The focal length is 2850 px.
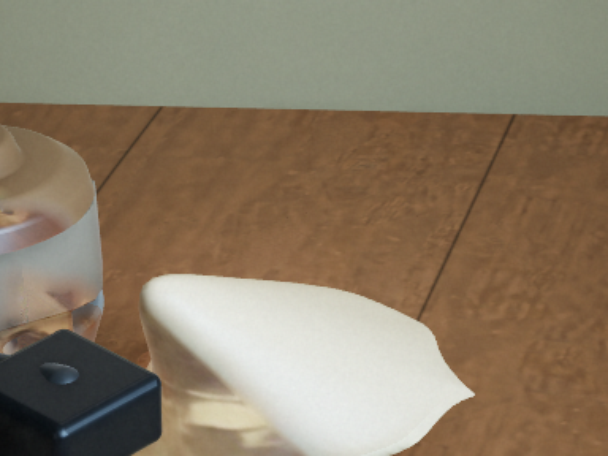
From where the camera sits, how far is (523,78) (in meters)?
1.488

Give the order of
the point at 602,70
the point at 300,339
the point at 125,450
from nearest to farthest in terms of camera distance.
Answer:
the point at 125,450 → the point at 300,339 → the point at 602,70

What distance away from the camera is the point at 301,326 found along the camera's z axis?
112.8 centimetres

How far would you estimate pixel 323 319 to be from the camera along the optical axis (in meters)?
1.140

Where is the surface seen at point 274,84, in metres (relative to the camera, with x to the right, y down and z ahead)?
(-0.016, -0.076, 1.515)

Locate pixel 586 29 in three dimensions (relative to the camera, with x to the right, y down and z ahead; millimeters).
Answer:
(146, -102, 1469)

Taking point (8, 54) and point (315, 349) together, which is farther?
point (8, 54)

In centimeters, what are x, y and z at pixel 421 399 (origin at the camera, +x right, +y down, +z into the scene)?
(4.7, 6.8, 113.5)

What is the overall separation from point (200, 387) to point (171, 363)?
0.048 ft

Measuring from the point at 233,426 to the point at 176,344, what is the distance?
0.131ft

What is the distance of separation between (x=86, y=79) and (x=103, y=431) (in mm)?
761

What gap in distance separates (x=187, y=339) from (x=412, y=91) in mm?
423

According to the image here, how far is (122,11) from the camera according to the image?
1.513 meters

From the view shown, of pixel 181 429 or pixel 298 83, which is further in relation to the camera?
pixel 298 83

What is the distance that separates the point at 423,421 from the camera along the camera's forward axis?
1.134 metres

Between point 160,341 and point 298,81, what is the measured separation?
420 mm

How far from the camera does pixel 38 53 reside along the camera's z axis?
1.533 metres

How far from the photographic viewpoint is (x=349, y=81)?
1507 millimetres

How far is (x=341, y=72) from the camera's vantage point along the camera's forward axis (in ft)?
4.938

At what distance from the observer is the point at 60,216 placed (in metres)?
1.202

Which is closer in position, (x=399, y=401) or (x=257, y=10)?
(x=399, y=401)

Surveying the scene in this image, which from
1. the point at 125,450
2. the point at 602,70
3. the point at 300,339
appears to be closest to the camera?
the point at 125,450

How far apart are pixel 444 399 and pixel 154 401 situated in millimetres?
355
